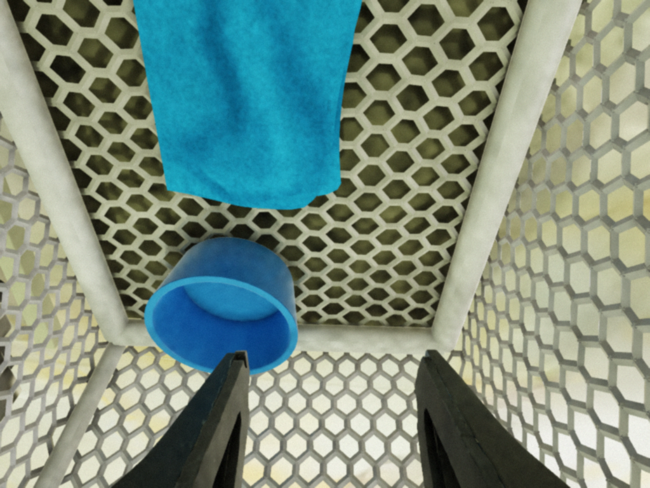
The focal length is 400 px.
Straight-line distance, pixel (557, 218) to the mesh container @ (426, 230): 4 inches.
Straight-line distance, the blue bowl @ (209, 316) to pixel (100, 291): 4 inches.
Straight-line distance, pixel (540, 315) to pixel (376, 363): 7 inches.
Straight-line distance, pixel (259, 345) to pixel (263, 39): 9 inches.
When the mesh container @ (426, 230) and the blue bowl @ (209, 316) are compared by camera distance, the farther is the blue bowl.
The distance from the camera to pixel (100, 291) is 13 inches.
The camera is separated from pixel (259, 345) by 14 inches.
The estimated depth of pixel (540, 315) from the camera is 10 inches.
